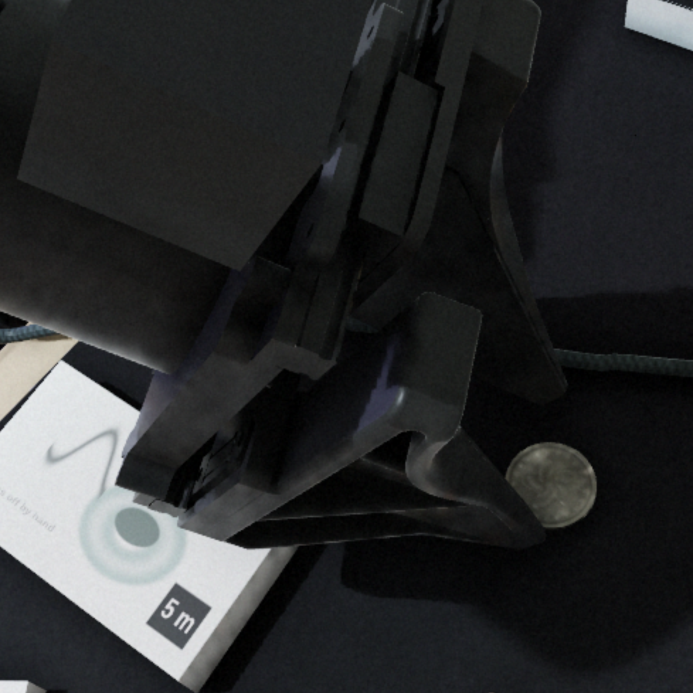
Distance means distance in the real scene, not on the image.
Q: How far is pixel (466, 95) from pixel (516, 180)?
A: About 5.7 in.
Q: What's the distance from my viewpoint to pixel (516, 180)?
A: About 12.7 in.
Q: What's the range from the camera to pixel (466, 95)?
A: About 7.1 in.
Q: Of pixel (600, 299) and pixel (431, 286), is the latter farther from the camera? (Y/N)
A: N.
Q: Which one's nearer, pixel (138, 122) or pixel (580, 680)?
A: Pixel (138, 122).
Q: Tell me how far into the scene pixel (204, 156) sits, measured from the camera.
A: About 3.8 in.
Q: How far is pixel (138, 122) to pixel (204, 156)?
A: About 0.3 in.
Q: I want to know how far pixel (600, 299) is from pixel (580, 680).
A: About 4.2 in.
